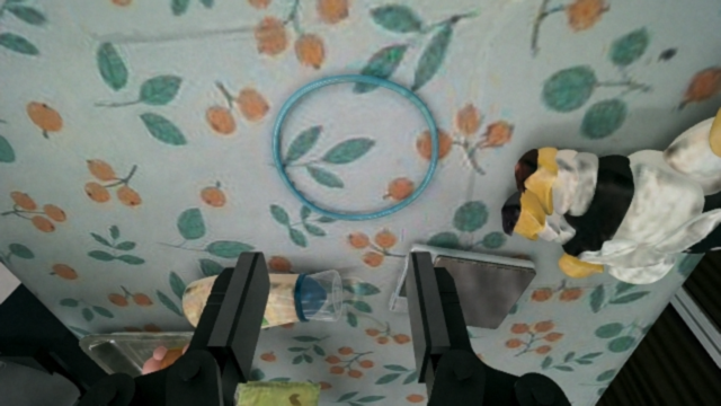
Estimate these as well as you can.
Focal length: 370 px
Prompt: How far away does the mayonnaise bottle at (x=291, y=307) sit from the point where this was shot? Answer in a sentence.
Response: The camera is 35.4 centimetres from the mayonnaise bottle at (x=291, y=307).

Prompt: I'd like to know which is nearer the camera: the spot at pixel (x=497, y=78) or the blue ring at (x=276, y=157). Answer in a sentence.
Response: The nearer one is the spot at pixel (x=497, y=78).

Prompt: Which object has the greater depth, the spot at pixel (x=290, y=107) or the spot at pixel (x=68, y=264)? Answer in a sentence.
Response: The spot at pixel (x=68, y=264) is the more distant one.

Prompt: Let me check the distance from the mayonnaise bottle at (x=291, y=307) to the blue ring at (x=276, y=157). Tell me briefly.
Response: Estimated: 15.0 centimetres.

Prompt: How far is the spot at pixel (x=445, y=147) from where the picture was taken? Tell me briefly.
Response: Depth: 28.8 centimetres.

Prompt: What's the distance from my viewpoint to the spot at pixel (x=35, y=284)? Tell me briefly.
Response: Somewhere near 41.3 centimetres.

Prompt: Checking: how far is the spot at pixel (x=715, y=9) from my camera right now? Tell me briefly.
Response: Around 22.4 centimetres.

